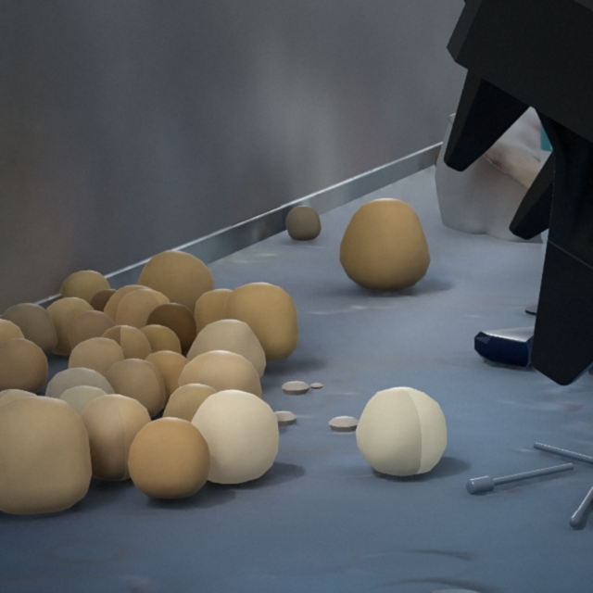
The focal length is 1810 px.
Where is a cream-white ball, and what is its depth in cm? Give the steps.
Position in the image: (406, 430)
Endpoints: (355, 431), (446, 431)
Apparent span = 446 - 355 = 91 px
True span ~ 3.2 cm
Depth = focal length * true span / apparent span = 1810 * 3.2 / 91 = 63.6 cm
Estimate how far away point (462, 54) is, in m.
0.35
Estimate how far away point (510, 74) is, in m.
0.35
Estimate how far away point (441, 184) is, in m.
1.24
